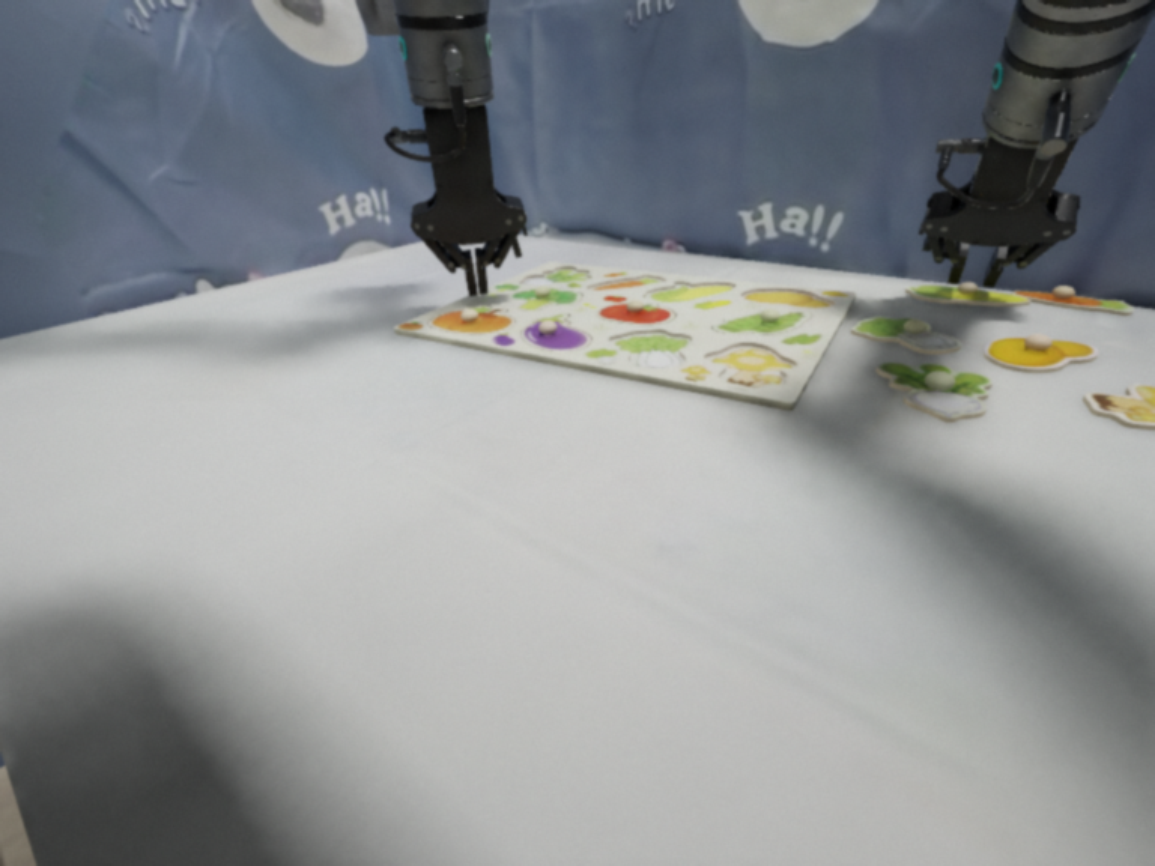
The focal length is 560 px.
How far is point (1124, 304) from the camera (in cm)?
41.4
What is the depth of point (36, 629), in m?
0.19
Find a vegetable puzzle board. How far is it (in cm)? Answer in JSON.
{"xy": [797, 358], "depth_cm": 34.8}
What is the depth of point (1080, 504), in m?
0.22
